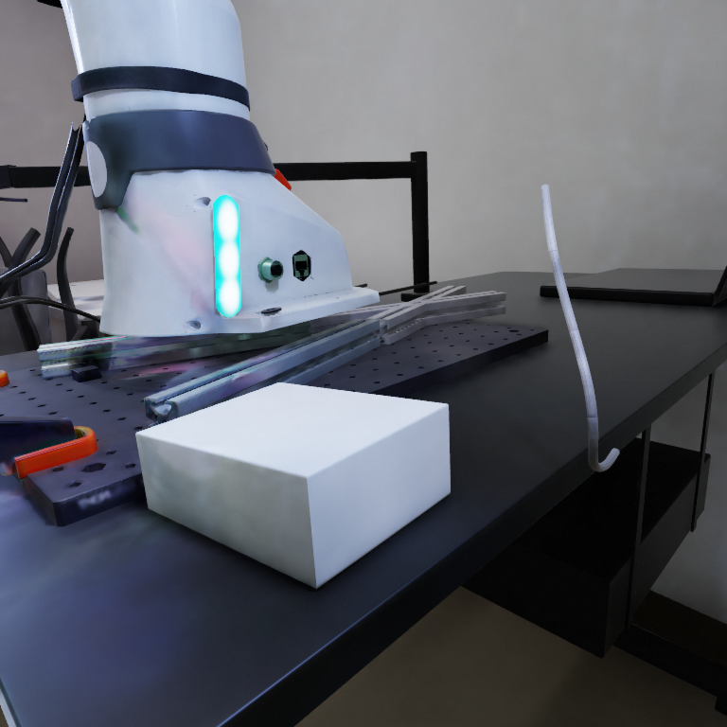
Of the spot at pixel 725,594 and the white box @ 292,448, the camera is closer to the white box @ 292,448.
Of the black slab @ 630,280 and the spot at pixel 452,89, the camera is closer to the black slab @ 630,280.
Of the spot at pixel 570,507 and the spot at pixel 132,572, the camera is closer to the spot at pixel 132,572.
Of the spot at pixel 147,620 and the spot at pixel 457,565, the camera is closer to the spot at pixel 147,620.
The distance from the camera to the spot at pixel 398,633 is 18.5 cm.
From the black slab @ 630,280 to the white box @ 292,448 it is 82.1 cm.
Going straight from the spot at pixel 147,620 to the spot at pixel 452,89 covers 146.9 cm.
